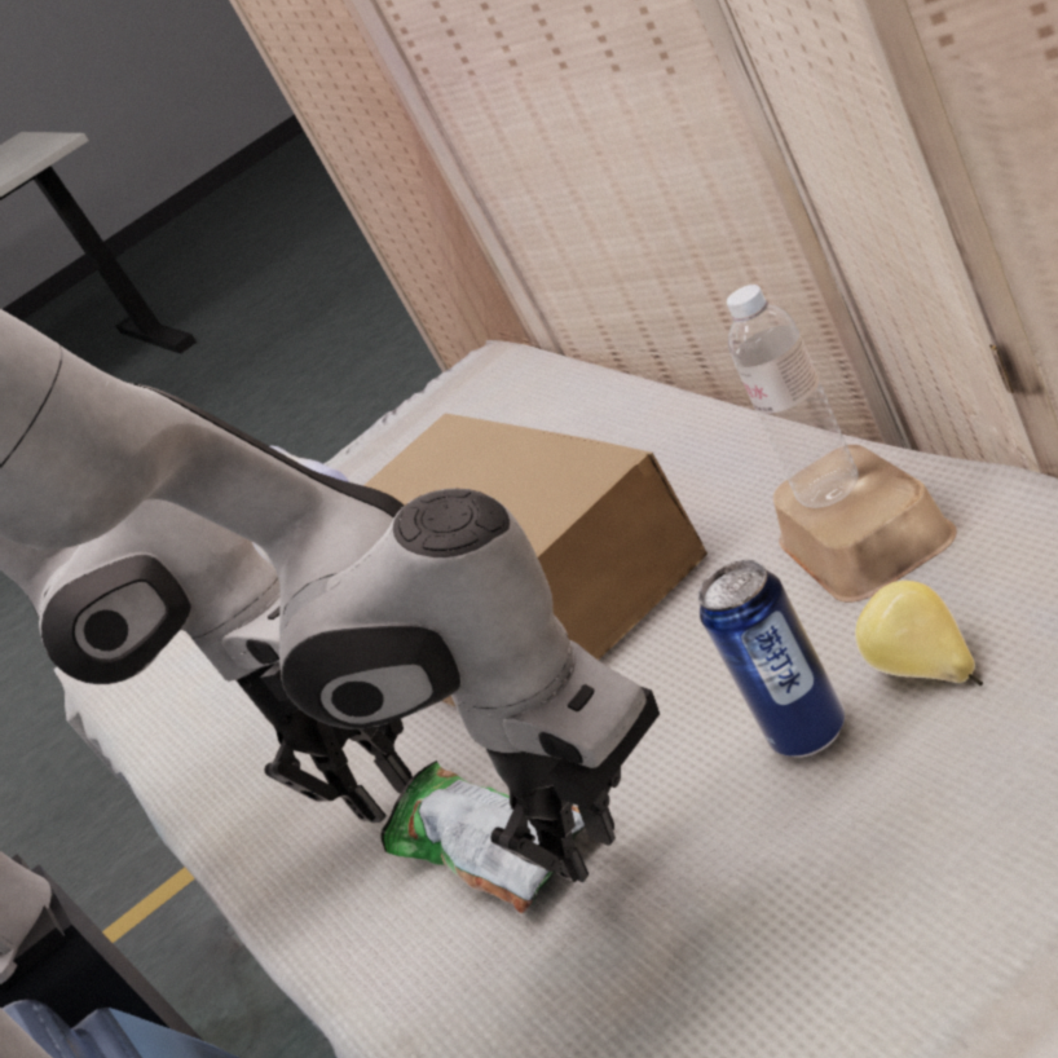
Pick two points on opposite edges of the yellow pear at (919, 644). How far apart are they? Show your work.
Real size ≈ 7.1 cm
Endpoints: (916, 677), (927, 585)
Size in the image = sqrt((927 - 916)^2 + (677 - 585)^2) = 93 px
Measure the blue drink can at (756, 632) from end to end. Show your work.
Real size ≈ 16.0 cm
Endpoints: (723, 566), (816, 752)
Size in the image = sqrt((816 - 723)^2 + (752 - 566)^2) = 208 px
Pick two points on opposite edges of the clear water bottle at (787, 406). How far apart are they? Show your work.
Real size ≈ 5.8 cm
Endpoints: (760, 419), (823, 391)
Size in the image = sqrt((823 - 760)^2 + (419 - 391)^2) = 69 px
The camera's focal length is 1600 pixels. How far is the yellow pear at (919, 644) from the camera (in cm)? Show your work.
Distance from the camera = focal length * real size / size in the image = 1600 * 7.1 / 93 = 122.2 cm
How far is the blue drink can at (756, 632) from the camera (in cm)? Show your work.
Distance from the camera = focal length * real size / size in the image = 1600 * 16.0 / 208 = 123.1 cm
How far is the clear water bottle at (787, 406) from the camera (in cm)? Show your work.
Distance from the camera = focal length * real size / size in the image = 1600 * 5.8 / 69 = 134.5 cm
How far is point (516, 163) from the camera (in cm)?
190.5
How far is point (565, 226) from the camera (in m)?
1.94
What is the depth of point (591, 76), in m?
1.75
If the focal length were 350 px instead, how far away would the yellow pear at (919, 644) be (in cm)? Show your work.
Distance from the camera = focal length * real size / size in the image = 350 * 7.1 / 93 = 26.7 cm
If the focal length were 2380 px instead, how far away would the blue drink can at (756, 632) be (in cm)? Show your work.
Distance from the camera = focal length * real size / size in the image = 2380 * 16.0 / 208 = 183.1 cm
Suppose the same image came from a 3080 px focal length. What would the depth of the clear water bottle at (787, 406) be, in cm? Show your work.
Distance from the camera = focal length * real size / size in the image = 3080 * 5.8 / 69 = 258.9 cm
